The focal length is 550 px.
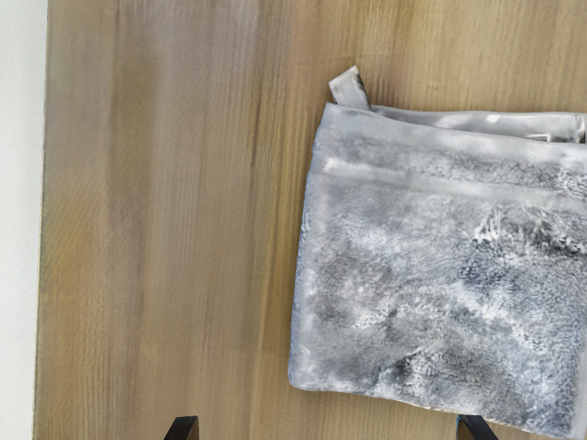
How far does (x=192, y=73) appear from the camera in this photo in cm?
35.2

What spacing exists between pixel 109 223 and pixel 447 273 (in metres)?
0.225

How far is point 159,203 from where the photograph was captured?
367 mm

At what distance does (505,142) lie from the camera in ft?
0.993

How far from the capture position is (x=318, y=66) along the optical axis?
335 millimetres

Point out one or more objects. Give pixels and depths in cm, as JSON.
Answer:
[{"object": "gray cloth", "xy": [513, 228], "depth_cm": 30.2}]

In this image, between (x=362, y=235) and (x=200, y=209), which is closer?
(x=362, y=235)

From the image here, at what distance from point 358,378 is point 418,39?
204 mm

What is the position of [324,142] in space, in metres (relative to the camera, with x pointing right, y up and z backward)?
(0.018, 0.044, -0.312)

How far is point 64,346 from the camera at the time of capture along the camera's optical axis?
395 millimetres

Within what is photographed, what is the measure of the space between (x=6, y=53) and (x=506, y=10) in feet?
3.717

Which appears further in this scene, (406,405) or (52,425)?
(52,425)

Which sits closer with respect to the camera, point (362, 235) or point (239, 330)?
point (362, 235)

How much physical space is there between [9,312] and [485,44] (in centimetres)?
121.7

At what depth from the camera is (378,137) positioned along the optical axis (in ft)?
1.014

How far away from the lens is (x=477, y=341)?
0.319m

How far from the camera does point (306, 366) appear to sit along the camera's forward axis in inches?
12.94

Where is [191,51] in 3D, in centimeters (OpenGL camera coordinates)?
(-6.5, 10.7, -35.0)
